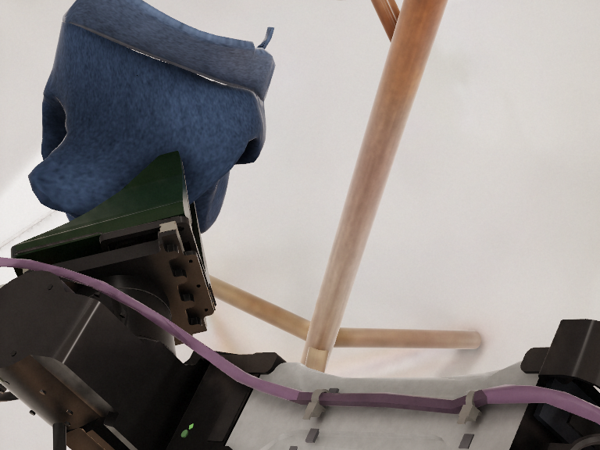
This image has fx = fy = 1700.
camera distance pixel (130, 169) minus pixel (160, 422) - 17 centimeters.
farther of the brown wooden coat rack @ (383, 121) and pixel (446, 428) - The brown wooden coat rack @ (383, 121).
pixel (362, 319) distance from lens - 212 centimeters.
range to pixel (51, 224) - 214 centimeters.
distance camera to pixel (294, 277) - 214 centimeters.
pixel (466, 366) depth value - 211 centimeters.
